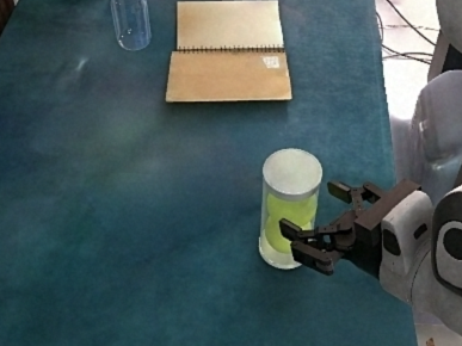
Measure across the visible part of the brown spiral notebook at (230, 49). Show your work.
Physical size ≈ 21.1 cm
Edges: (172, 51), (284, 49)
Apparent size = √((284 - 172)² + (51 - 49)²) = 112 px
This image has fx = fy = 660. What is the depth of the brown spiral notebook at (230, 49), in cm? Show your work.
Depth = focal length × physical size / apparent size = 660 × 21.1 / 112 = 124.3 cm
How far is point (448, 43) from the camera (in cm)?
154.3
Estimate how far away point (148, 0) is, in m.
1.35
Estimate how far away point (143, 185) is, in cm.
102.6
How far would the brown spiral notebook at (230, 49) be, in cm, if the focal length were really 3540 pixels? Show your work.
Depth = focal length × physical size / apparent size = 3540 × 21.1 / 112 = 666.9 cm
